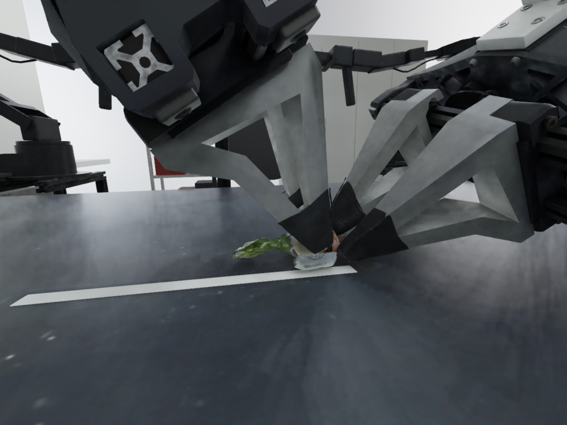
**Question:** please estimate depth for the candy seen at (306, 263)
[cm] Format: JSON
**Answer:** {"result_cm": 13.1}

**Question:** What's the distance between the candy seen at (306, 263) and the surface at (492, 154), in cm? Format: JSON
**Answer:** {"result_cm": 8.6}

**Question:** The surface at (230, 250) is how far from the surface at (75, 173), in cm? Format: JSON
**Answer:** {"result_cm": 61.0}

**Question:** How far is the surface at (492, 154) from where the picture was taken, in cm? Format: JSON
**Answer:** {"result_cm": 10.3}

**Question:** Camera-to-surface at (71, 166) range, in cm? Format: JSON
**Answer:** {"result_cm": 60.0}

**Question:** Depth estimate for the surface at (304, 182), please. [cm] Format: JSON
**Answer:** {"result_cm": 11.4}

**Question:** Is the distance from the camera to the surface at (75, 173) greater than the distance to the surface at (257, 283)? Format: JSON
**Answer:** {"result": true}

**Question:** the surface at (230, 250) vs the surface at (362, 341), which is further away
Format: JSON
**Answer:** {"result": "surface at (230, 250)"}

